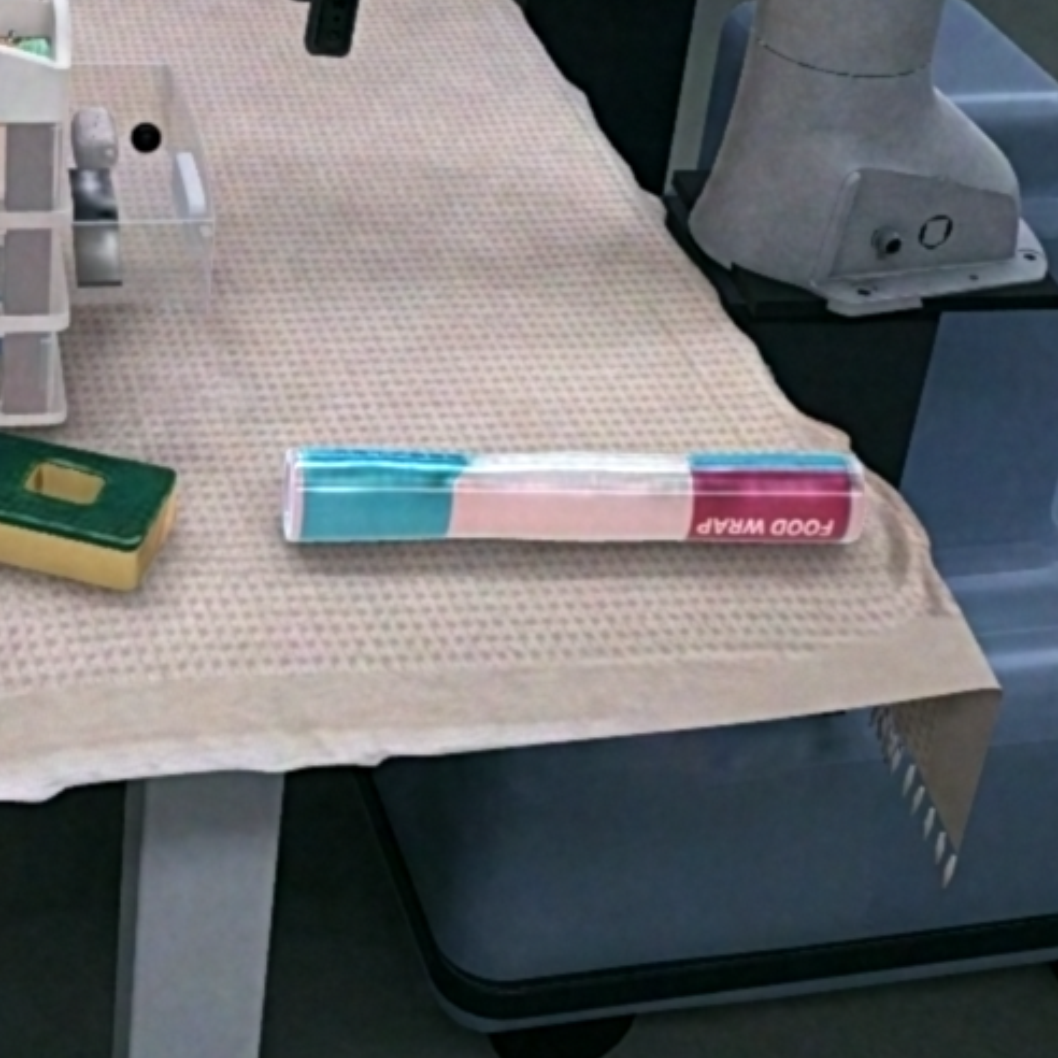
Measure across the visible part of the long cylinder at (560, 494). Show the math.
Actual size ~ 30.0 cm
Opposite edges: (282, 494), (866, 494)
Apparent size = 866 - 282 = 584 px
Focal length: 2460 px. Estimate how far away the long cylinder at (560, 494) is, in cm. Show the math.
Depth = focal length * actual size / apparent size = 2460 * 30.0 / 584 = 126.4 cm
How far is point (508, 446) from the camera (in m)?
1.337
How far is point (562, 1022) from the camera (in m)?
1.799
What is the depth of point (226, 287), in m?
1.460
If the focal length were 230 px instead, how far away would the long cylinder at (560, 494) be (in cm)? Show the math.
Depth = focal length * actual size / apparent size = 230 * 30.0 / 584 = 11.8 cm
